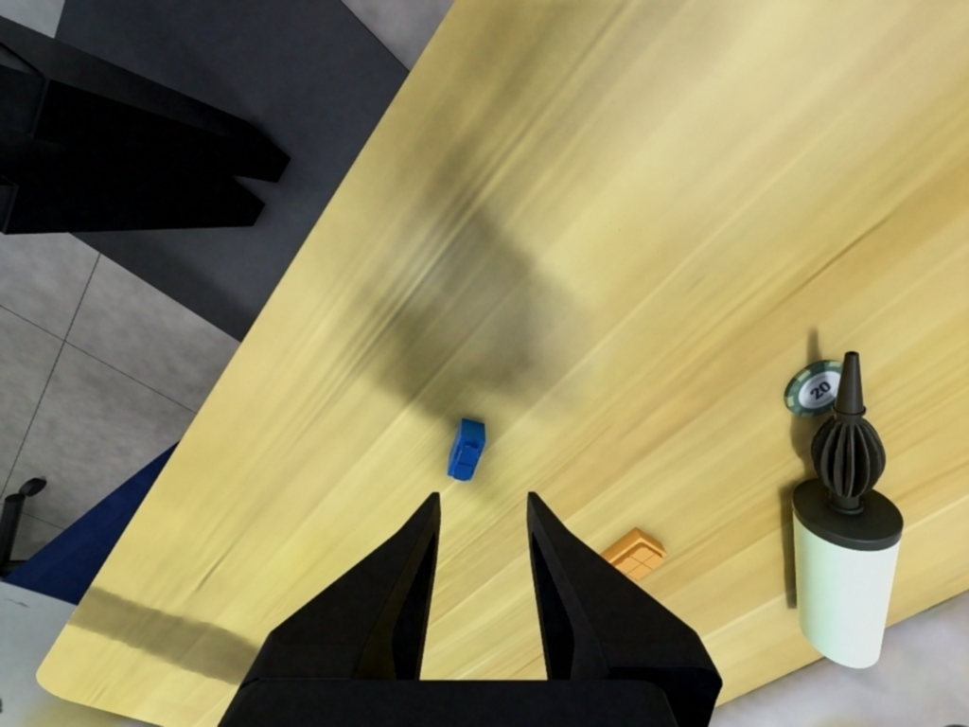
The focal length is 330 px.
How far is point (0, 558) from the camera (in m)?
1.109
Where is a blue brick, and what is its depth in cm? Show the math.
Pixel: (468, 456)
Edges: (456, 479), (476, 421)
Size in pixels = sqrt((476 - 456)**2 + (479 - 421)**2) = 61 px
Actual size ~ 3.7 cm
Distance = focal length * actual size / size in pixels = 330 * 3.7 / 61 = 20.0 cm
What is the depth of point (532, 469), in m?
0.230
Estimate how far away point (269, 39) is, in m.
0.504
